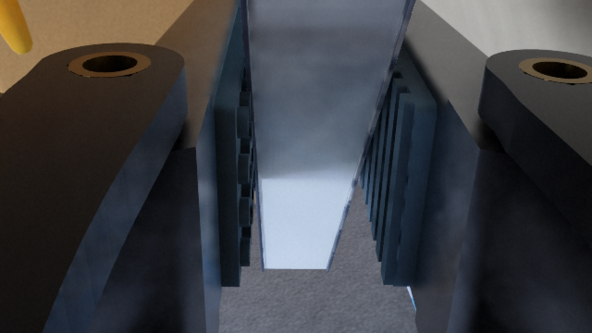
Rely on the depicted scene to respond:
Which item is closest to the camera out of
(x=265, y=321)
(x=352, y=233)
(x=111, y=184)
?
(x=111, y=184)

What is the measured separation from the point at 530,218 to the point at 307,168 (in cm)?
4.2

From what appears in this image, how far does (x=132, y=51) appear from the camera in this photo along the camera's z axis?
50 mm

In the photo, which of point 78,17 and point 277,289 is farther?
point 78,17

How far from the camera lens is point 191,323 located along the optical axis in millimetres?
52

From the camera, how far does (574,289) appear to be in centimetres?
5.1

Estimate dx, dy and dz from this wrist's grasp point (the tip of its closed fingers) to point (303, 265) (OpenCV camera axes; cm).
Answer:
(0.0, 4.4, 2.1)

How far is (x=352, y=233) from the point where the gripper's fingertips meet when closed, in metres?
0.65

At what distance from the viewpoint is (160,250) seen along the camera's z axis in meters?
0.05

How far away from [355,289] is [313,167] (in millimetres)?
575

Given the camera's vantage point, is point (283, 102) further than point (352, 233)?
No

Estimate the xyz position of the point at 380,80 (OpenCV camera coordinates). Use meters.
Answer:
(0.009, -0.009, 0.065)

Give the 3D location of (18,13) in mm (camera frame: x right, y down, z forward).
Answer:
(-156, -86, 349)

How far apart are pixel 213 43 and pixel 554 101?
40 mm

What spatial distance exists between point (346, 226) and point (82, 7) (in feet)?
1.44

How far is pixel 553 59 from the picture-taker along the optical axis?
0.164 ft

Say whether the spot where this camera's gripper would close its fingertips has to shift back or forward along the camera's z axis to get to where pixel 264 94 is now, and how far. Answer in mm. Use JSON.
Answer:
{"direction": "back", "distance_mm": 45}

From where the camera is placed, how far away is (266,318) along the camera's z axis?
2.132 ft

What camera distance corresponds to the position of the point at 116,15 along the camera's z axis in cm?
81.5

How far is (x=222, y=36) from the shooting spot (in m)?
0.07

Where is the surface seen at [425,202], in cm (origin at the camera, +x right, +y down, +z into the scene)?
(1.3, 0.4, 6.3)

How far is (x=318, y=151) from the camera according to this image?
81 mm

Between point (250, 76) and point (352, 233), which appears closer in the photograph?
point (250, 76)

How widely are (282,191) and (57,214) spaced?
0.07m

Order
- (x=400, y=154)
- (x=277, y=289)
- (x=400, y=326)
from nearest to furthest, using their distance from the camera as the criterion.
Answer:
1. (x=400, y=154)
2. (x=400, y=326)
3. (x=277, y=289)

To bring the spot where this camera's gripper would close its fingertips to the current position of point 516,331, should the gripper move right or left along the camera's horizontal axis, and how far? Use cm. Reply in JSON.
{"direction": "right", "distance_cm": 1.7}
